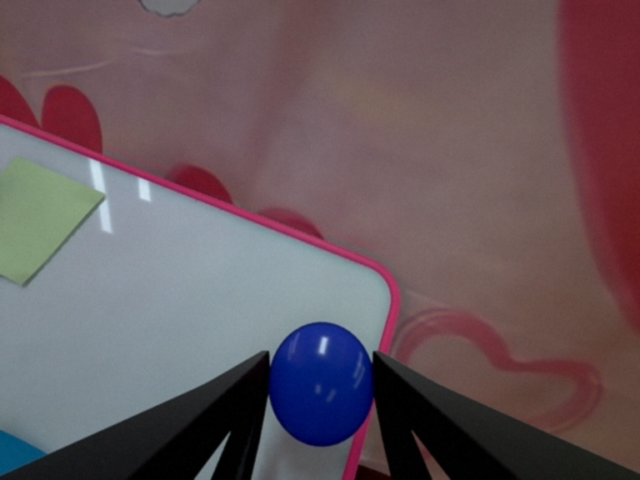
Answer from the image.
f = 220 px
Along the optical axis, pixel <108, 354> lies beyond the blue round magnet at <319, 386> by 56 millimeters.
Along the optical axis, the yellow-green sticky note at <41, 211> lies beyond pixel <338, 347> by 82 millimeters.
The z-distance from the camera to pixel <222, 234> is 162 millimeters.
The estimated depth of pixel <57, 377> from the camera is 128 millimeters.
